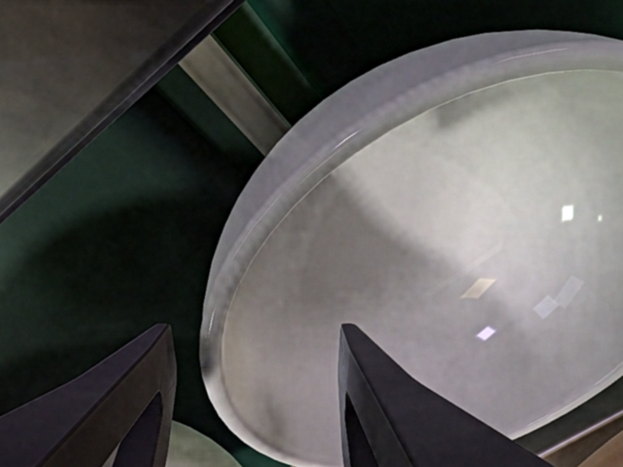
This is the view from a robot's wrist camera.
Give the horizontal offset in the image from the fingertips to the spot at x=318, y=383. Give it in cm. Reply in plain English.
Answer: The lateral move that lines the hand up with the spot at x=318, y=383 is 1.5 cm right.
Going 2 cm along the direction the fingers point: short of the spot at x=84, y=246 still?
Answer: Yes
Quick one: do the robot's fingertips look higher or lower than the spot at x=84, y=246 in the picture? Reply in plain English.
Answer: The robot's fingertips are lower in the picture.
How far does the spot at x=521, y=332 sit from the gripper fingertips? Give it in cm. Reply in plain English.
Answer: The Euclidean distance from the gripper fingertips to the spot at x=521, y=332 is 8.7 cm.
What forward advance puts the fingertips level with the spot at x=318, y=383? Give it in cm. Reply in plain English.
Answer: Moving straight along its axis, the tool tip reaches the level of the spot at x=318, y=383 after 2.5 cm.
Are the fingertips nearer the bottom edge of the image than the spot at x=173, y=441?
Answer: No.
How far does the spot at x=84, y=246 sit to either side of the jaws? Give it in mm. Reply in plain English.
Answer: The horizontal offset in the image from the tool tip to the spot at x=84, y=246 is 45 mm left.
